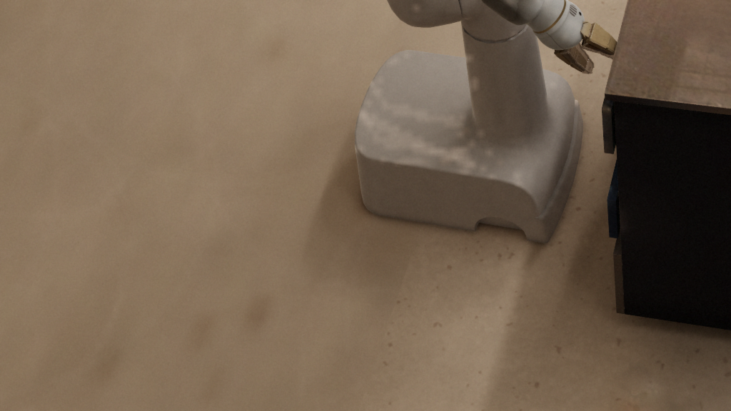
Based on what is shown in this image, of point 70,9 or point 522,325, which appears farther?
point 70,9

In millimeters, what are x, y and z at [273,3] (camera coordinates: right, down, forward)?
(-262, -574, 4134)

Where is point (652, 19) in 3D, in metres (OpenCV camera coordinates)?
(0.554, -0.358, 2.808)

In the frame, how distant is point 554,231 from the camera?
139.41 inches

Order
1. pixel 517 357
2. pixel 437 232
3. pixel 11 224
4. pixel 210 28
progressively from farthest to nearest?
pixel 210 28 → pixel 11 224 → pixel 437 232 → pixel 517 357

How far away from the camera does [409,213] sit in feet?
11.853

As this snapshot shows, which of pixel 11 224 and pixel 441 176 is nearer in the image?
pixel 441 176

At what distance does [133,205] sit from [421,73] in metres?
0.847

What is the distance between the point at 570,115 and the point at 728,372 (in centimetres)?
73.3

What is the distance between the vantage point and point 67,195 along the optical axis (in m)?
3.890

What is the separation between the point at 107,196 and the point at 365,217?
0.712m

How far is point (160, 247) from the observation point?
3.736 meters

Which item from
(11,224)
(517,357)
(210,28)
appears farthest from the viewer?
(210,28)

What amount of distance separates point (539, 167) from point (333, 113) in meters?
0.689

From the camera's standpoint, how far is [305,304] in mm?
3560

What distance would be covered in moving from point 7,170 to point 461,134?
1308mm

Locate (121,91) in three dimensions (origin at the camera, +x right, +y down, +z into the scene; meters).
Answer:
(-0.681, -0.317, 4.057)

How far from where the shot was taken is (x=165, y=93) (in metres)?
4.023

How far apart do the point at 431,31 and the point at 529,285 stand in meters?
0.854

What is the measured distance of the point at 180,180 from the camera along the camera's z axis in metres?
3.844

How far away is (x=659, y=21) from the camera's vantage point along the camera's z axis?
110.32 inches

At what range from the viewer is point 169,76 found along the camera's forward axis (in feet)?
13.300
